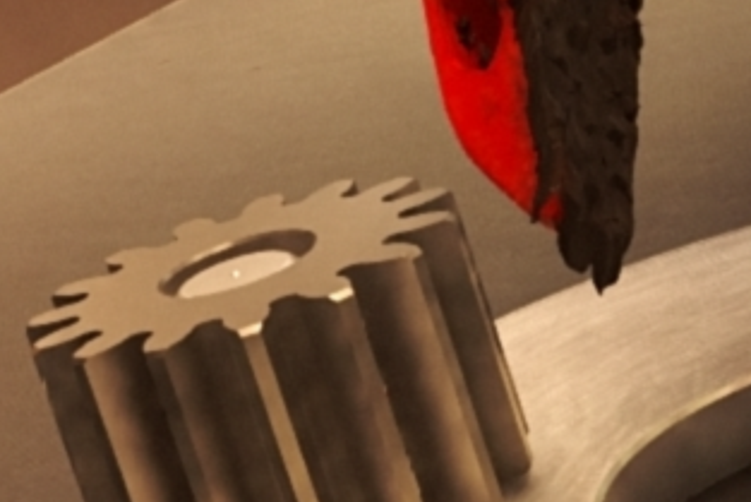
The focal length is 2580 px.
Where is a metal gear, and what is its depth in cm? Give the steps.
Position in the image: (171, 443)
Opposite edges: (72, 470), (496, 329)
Size in pixels = sqrt((496 - 72)**2 + (470 - 329)**2) = 447 px
Physical size ~ 4.1 cm
Distance = focal length * physical size / size in pixels = 2580 * 4.1 / 447 = 23.7 cm
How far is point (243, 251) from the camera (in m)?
0.25
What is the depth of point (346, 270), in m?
0.23
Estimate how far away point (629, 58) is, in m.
0.18
